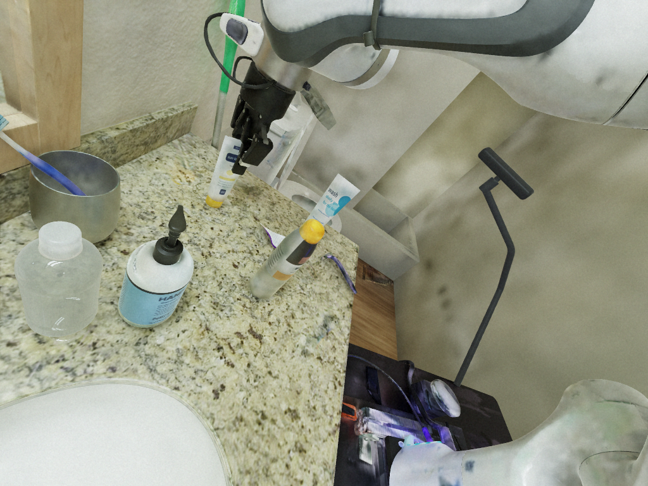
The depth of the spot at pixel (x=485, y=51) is 7 in.
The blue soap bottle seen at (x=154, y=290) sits 11 in from the camera.
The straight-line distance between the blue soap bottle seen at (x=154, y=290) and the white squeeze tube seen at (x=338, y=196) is 15 in.
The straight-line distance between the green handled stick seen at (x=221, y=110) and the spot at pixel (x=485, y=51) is 24 in.
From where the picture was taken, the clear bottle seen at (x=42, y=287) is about 9 in away.
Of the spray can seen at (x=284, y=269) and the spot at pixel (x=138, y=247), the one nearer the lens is the spot at pixel (x=138, y=247).
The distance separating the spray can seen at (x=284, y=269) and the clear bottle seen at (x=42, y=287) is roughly 10 in.
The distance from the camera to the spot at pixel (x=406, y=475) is 18 in.
